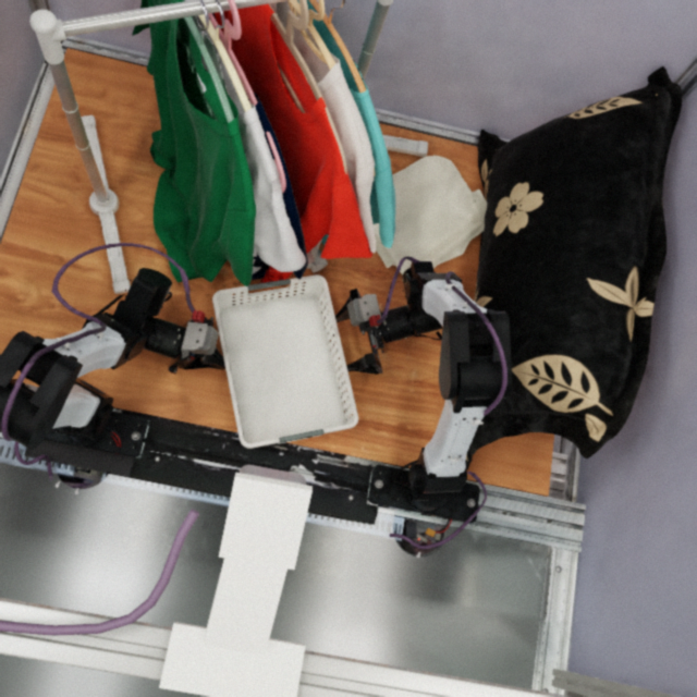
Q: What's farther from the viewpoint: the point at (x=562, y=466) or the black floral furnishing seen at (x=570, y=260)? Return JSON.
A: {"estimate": "point at (x=562, y=466)"}
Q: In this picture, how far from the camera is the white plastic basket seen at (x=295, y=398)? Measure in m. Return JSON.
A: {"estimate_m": 1.50}
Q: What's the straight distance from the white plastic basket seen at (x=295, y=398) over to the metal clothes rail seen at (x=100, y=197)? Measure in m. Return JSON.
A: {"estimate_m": 0.52}
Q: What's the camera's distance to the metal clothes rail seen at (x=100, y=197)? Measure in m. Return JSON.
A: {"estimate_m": 1.50}
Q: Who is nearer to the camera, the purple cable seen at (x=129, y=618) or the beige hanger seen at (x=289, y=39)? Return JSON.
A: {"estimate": "purple cable"}
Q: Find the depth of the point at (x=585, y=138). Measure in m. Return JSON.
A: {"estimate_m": 1.43}
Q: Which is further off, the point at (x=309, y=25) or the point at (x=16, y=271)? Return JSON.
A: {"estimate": "point at (x=16, y=271)"}
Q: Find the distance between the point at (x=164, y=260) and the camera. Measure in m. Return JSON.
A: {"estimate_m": 1.54}
